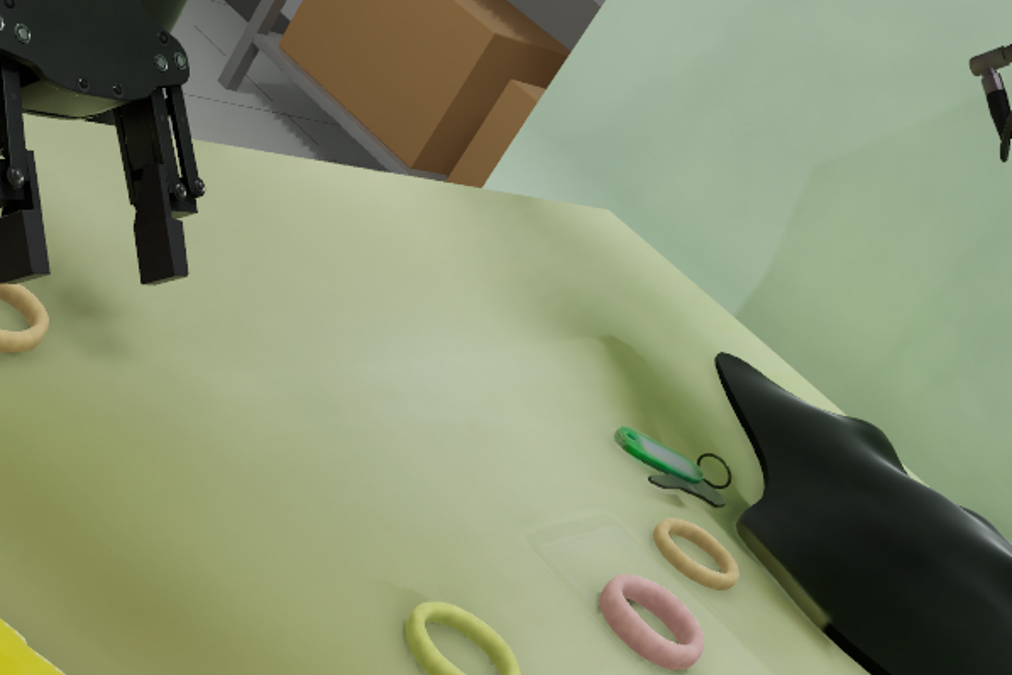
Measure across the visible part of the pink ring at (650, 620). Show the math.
Physical size ≈ 4.1 cm
Endpoints: (610, 580), (693, 663)
Size in the image = √((693 - 610)² + (663 - 580)²) = 117 px
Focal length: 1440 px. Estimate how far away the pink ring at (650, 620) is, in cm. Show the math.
Distance = focal length × physical size / size in the image = 1440 × 4.1 / 117 = 50.5 cm
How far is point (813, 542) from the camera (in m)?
0.661
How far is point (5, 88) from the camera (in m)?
0.421
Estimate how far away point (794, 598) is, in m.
0.625
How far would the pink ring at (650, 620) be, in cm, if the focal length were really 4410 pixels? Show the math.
Distance = focal length × physical size / size in the image = 4410 × 4.1 / 117 = 154.5 cm
